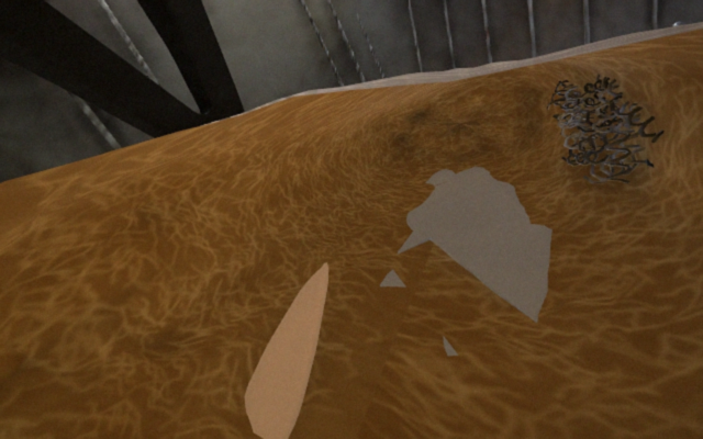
Q: What is the direct line distance between the gray steel wool scrubber at pixel <572, 119> and the wire drainer basket at pixel <141, 60>?
A: 5.8 inches
Q: What is the direct line distance between point <629, 47> and point <103, 389>?
A: 3.2 inches
Q: What is the direct line distance between point <439, 244> and point <240, 217>?
A: 2.1 inches
Q: What is the direct line distance between point <414, 205> and point <2, 272>?
A: 3.4 inches
Q: At what distance from the camera does point <439, 244> appear?
A: 2.4 inches
Q: Give me the range from the camera to the gray steel wool scrubber at pixel <572, 119>.
A: 2.5 inches
Q: Range to point <414, 205>?
A: 3.3 inches
